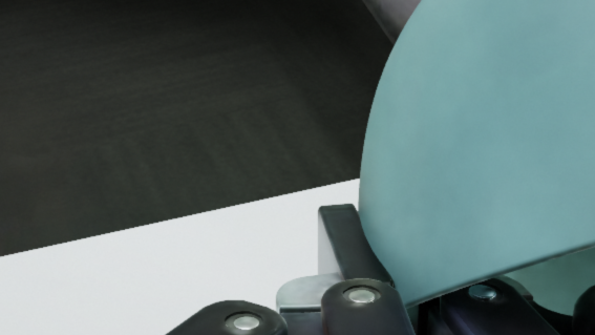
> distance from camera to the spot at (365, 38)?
161.2 cm
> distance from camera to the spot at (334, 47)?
158.2 cm
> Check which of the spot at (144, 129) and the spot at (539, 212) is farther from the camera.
the spot at (144, 129)
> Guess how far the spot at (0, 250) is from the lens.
114.8 cm
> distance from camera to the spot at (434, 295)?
12.6 cm
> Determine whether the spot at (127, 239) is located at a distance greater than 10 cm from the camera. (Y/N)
Y
